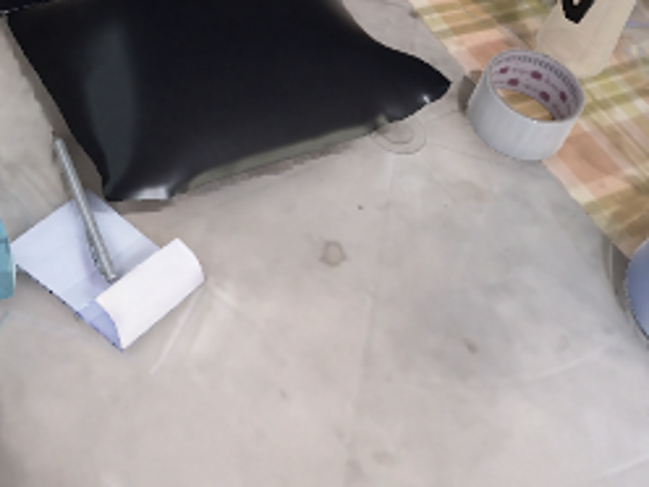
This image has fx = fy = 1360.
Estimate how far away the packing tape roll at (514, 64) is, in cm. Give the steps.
Real size ≈ 8.5 cm
Edge pixels: (479, 81), (571, 128)
Apparent size = sqrt((571 - 479)^2 + (128 - 81)^2) = 103 px
Depth = focal length * real size / apparent size = 1360 * 8.5 / 103 = 112.2 cm
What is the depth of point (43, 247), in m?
0.98
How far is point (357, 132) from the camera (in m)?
1.08
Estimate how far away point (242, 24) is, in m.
1.09
